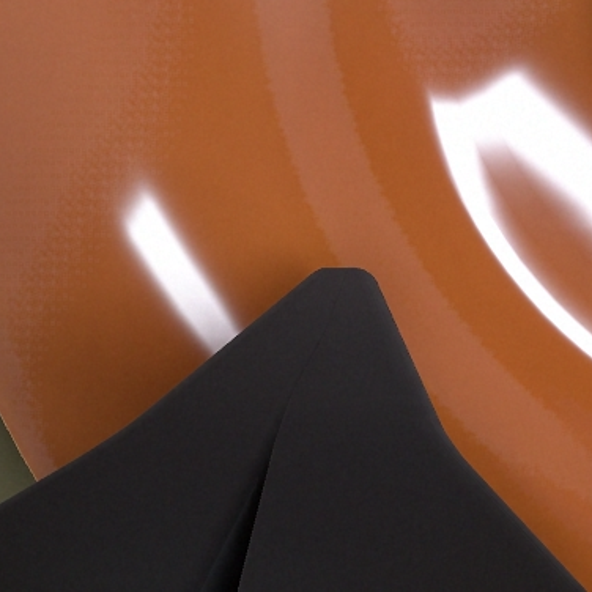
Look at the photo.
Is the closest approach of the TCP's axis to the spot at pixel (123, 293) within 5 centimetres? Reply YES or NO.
YES
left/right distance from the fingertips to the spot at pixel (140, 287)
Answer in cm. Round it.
left by 2 centimetres
